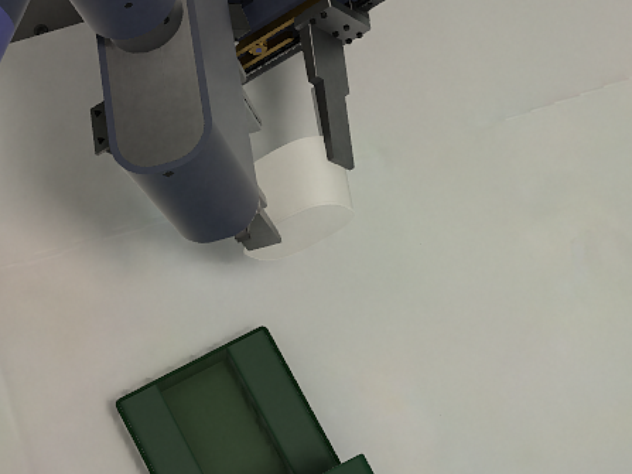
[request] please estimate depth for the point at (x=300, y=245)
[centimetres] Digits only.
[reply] 100.2
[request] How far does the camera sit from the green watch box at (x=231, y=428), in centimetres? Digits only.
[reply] 109.8
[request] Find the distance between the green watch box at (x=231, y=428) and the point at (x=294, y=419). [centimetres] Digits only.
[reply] 4.8
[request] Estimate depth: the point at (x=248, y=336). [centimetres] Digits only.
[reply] 108.6
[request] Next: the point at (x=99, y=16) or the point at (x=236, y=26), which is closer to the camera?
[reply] point at (x=99, y=16)
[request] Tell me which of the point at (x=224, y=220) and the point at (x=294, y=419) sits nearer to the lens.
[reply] point at (x=224, y=220)
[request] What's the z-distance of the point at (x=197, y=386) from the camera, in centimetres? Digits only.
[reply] 110.5
